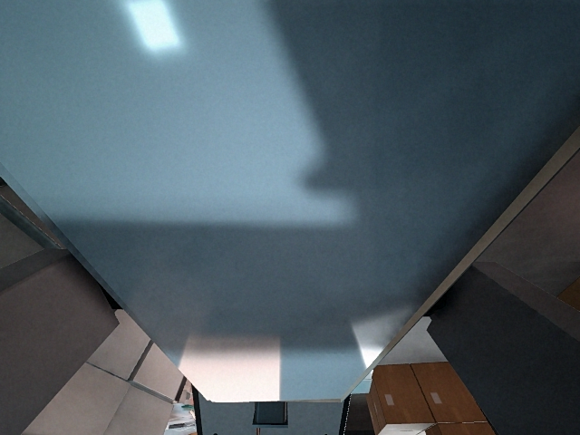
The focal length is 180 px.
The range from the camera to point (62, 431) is 19.6 cm.
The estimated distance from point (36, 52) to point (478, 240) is 5.4 cm.
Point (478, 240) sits 2.8 cm from the camera.
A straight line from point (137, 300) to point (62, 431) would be 34.9 cm long.
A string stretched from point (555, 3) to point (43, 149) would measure 4.6 cm.
